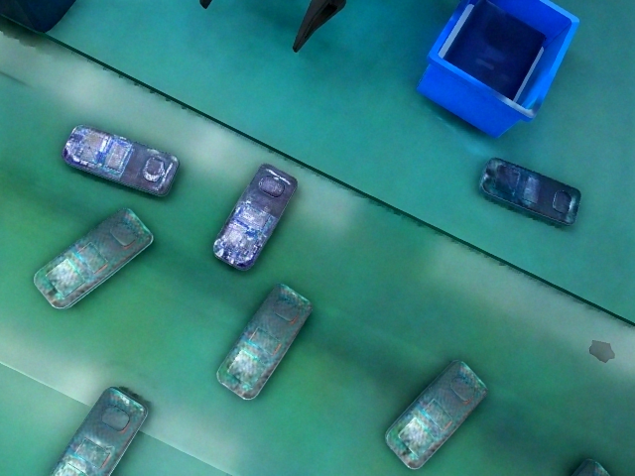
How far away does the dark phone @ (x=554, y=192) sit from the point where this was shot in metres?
Around 0.55 m.

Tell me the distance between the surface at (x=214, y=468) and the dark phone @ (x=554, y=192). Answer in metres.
Around 0.47 m.

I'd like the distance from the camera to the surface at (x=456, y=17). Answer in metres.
Around 0.52 m.

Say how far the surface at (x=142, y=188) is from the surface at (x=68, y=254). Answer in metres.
Around 0.10 m.

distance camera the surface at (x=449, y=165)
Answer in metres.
Around 0.55 m.

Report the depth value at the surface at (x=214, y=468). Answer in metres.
Around 0.47 m.

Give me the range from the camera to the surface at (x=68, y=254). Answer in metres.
Around 0.48 m.

